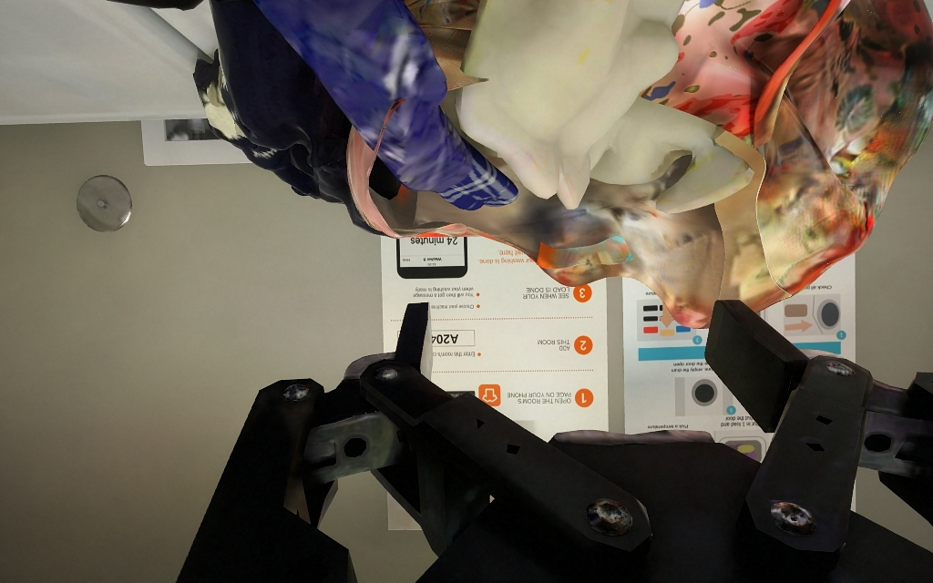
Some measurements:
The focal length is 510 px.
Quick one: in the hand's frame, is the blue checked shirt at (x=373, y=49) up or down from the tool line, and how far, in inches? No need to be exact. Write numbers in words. Up three inches
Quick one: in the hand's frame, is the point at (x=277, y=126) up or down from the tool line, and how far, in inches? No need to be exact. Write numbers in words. Up one inch
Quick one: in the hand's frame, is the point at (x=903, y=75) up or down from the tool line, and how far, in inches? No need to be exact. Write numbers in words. Up three inches
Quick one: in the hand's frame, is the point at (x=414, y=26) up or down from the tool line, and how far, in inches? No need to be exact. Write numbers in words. Up four inches
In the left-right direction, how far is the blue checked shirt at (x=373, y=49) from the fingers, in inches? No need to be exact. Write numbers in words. Left three inches
